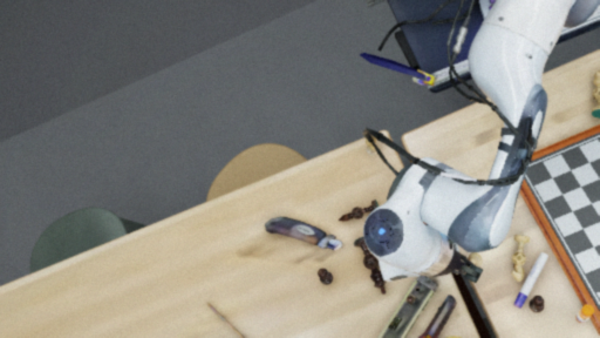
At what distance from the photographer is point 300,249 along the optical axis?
4.598ft

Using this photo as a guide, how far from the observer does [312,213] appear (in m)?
1.428

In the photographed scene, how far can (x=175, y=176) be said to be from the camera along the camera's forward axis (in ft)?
8.799

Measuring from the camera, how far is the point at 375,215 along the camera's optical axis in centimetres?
96.2

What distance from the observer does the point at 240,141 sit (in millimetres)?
2671

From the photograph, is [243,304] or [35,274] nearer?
[243,304]

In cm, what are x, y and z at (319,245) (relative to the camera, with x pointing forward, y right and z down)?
(137.9, 4.1, 16.4)

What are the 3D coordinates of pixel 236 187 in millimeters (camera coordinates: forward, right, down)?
(1831, -181, 52)

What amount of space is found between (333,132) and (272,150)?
78.1cm

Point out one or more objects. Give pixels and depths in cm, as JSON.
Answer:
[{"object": "utility knife", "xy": [320, 241], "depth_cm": 138.1}, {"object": "long grey block", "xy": [429, 285], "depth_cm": 129.1}]

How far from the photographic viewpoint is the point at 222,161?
2.658 metres

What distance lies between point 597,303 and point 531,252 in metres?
0.149

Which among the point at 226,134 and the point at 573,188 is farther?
the point at 226,134

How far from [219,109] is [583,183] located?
5.699 ft

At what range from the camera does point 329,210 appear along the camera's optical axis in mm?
1420

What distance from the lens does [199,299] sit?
1.411m

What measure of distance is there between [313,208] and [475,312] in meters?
0.771

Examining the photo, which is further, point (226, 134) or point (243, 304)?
point (226, 134)
